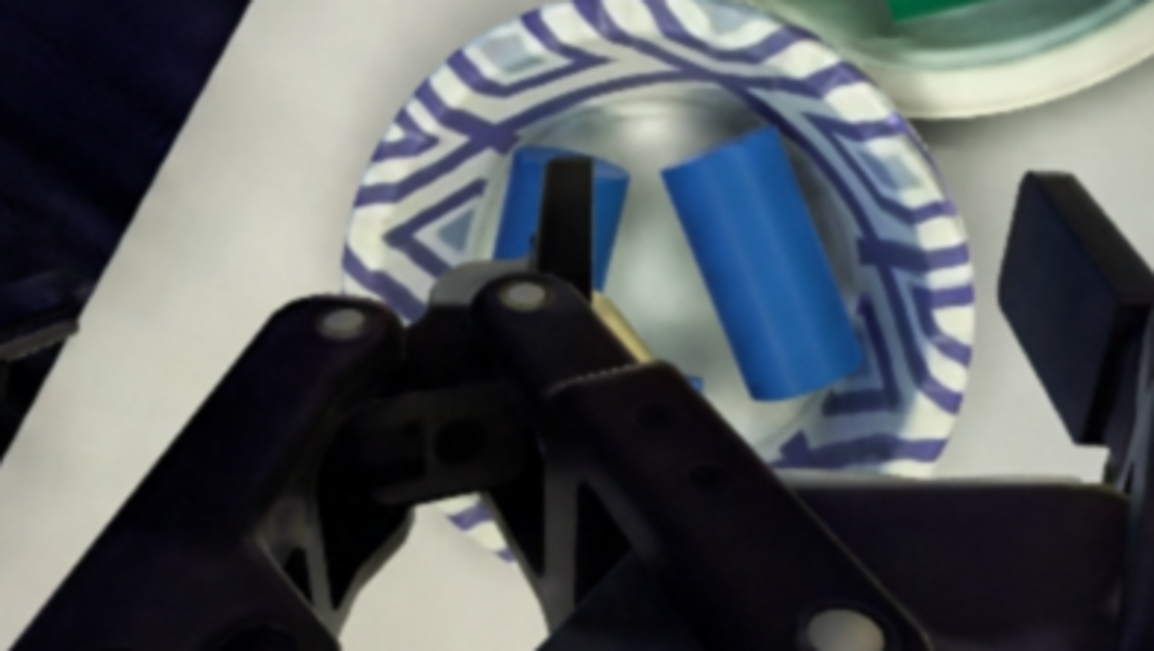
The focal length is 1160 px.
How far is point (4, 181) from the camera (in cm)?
122.5
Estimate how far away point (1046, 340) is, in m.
0.153
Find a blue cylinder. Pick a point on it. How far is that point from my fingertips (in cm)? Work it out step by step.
Where the fingertips would meet: at (793, 210), depth ≈ 17.2 cm
Blue cylinder: at (749, 175), depth ≈ 26.1 cm
Forward = object depth − fingertip depth = 26.1 − 17.2 = 8.9 cm
Right of the fingertips ≈ 0.5 cm
Down from the fingertips ≈ -1.4 cm
Straight-line distance = √(forward² + right² + down²) = √(8.9² + 0.5² + (-1.4)²) = 9.0 cm
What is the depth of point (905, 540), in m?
0.094
